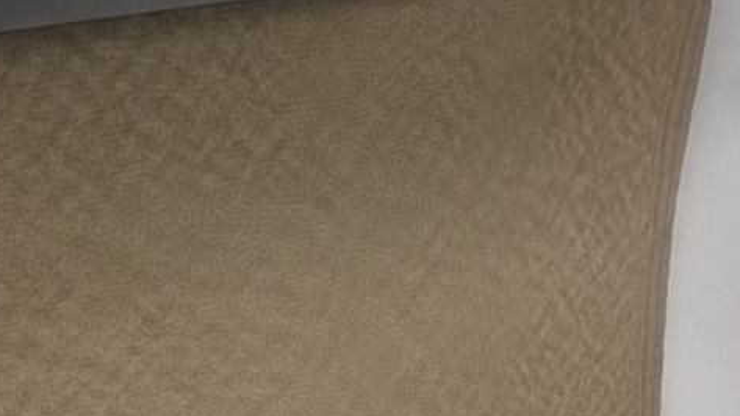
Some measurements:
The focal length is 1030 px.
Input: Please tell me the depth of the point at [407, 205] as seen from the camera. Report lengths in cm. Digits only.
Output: 35.2
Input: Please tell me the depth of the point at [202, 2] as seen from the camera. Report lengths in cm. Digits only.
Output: 114.5
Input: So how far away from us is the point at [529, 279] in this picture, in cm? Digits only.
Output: 39.7
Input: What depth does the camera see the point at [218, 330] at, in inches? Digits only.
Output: 12.9
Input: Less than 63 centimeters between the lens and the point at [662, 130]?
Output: yes
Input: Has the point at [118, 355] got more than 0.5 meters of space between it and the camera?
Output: no
